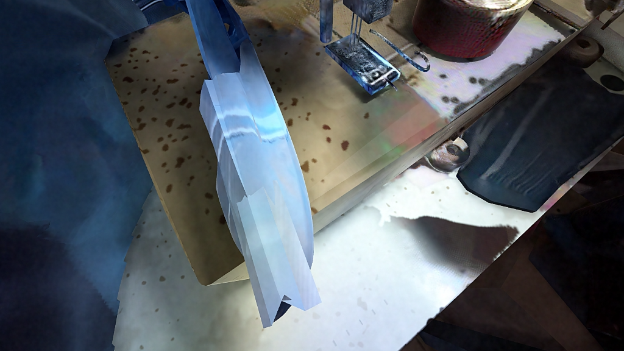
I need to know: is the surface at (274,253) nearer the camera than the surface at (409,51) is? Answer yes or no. yes
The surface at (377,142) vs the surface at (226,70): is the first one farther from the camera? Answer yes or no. yes
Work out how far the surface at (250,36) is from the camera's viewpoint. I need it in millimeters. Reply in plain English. 170mm, roughly.
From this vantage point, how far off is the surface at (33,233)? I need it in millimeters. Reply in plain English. Roughly 144mm from the viewpoint.
